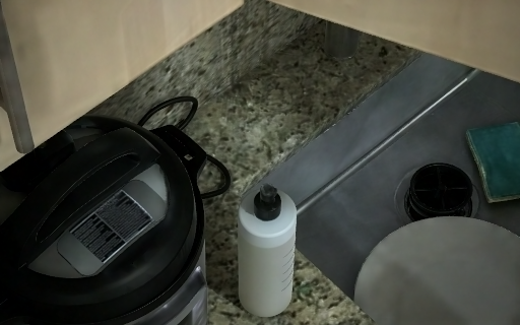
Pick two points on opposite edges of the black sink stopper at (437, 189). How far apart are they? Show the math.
Real size ~ 8.6 cm
Edges: (408, 192), (472, 186)
Size in pixels = sqrt((472 - 408)**2 + (192 - 186)**2) = 64 px
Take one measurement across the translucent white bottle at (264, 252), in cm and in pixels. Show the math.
Real size ~ 6.0 cm
Edges: (237, 252), (294, 252)
Size in pixels = 294 - 237 = 57 px
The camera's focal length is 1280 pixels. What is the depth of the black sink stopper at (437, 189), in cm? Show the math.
Depth = focal length * real size / size in pixels = 1280 * 8.6 / 64 = 172.0 cm
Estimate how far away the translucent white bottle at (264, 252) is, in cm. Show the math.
Depth = focal length * real size / size in pixels = 1280 * 6.0 / 57 = 134.7 cm
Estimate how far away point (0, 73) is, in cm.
71.9
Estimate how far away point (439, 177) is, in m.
1.71
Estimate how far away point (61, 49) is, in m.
0.80
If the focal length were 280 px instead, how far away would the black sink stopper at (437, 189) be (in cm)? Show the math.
Depth = focal length * real size / size in pixels = 280 * 8.6 / 64 = 37.6 cm
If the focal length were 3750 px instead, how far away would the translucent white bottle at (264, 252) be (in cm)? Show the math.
Depth = focal length * real size / size in pixels = 3750 * 6.0 / 57 = 394.7 cm
